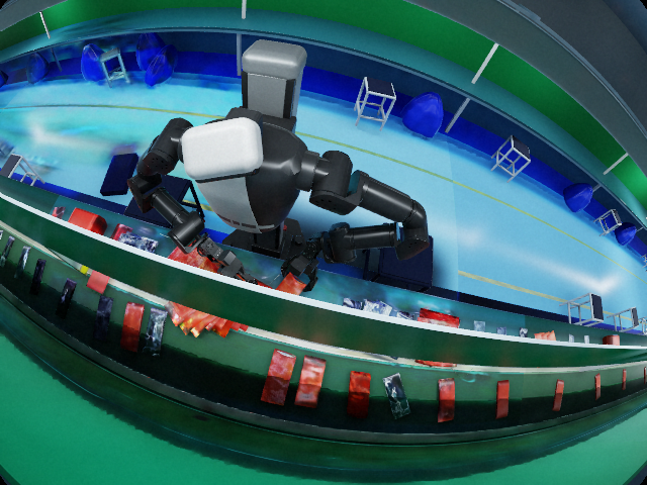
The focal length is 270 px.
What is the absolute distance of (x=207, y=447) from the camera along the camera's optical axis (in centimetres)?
52.5

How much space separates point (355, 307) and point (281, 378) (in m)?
0.416

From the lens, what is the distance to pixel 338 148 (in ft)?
8.110

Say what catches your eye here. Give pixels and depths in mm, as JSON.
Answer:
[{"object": "red marbled sleeve", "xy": [281, 380], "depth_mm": 935}, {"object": "green conveyor belt", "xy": [225, 376], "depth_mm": 919}, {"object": "red streaked sleeve", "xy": [315, 372], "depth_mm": 973}, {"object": "dark marbled slab", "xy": [157, 335], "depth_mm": 918}, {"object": "cream guide rail", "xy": [302, 344], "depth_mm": 1020}]

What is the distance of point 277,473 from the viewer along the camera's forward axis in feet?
1.583

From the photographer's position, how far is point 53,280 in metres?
0.881

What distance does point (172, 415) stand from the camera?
66.6 cm

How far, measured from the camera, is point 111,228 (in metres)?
1.057

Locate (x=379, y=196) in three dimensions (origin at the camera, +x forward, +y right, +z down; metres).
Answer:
(0.676, 0.141, -0.116)

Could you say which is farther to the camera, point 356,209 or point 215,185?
point 356,209

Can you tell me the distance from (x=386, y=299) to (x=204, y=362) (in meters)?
0.803

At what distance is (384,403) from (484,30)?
3.862ft

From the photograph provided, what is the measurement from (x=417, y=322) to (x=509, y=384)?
129.6 cm

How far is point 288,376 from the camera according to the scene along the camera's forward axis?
94.6cm

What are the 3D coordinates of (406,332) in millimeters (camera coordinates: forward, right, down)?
(344, 112, 121)

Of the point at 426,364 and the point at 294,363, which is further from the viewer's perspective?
the point at 426,364

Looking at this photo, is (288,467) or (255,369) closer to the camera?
(288,467)

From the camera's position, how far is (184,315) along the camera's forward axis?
951 millimetres
